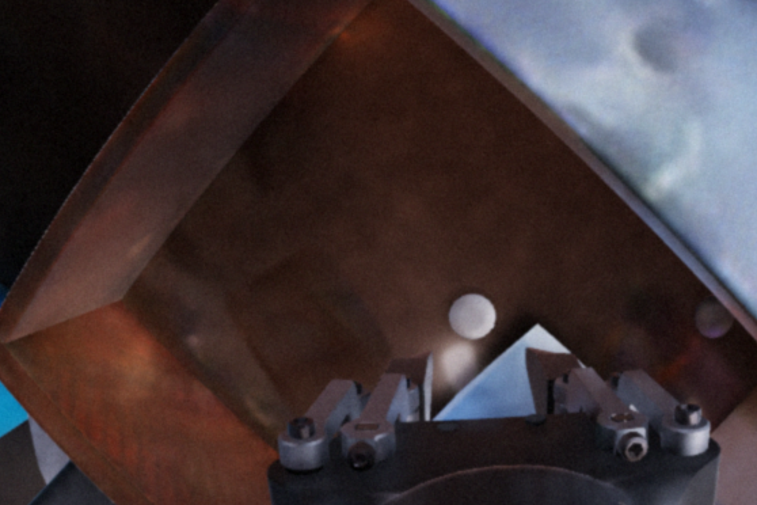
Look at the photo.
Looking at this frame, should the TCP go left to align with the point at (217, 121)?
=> Yes
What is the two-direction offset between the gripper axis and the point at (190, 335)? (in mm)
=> It's 161 mm left and 22 mm down in the gripper's frame.
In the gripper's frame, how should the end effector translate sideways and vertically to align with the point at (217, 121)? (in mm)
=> The alignment correction needed for the point at (217, 121) in the end effector's frame is 118 mm left and 94 mm up.
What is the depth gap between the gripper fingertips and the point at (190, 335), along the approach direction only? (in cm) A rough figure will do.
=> Roughly 10 cm ahead of the tips.
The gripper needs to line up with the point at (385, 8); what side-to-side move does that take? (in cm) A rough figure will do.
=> For the point at (385, 8): 5 cm left.
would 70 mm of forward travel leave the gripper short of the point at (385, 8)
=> Yes
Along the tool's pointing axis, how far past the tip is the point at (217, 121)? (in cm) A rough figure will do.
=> 5 cm along the approach axis.
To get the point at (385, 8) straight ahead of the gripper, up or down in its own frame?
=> You'd move up.
